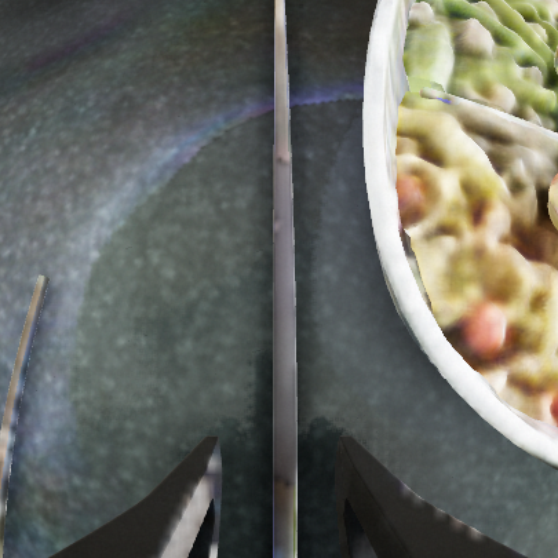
how far is the point at <440, 214> off the gripper centerline, left or right? Round it. Use a full sentence.
The horizontal offset in the image from the tool tip to the point at <440, 214> is 0.04 m right.
The chopstick at <284, 374> is how far from the camera? Round it. Use a full sentence.
From the lens, the chopstick at <284, 374> is about 0.11 m away.
How far forward is the point at <287, 321>, measured from the fingertips along where the gripper points? Round it. Use a full sentence.
Measured along the approach axis, the fingertips are short of the point at <287, 321> by 0.03 m.
Does the ray from the fingers go within 0.023 m of the chopstick at <284, 374>? (Y/N)
Y
my fingertips and the point at <287, 70>: how far apart? Round it. Use a full sentence.
The separation between the fingertips and the point at <287, 70> measures 0.12 m.
The gripper should point straight at the point at <287, 321>. How far must it move in each in-plane direction? Round it. Use a full sentence.
Depth aside, aligning with the point at <287, 321> needs a move of 0.00 m right and 0.02 m up.
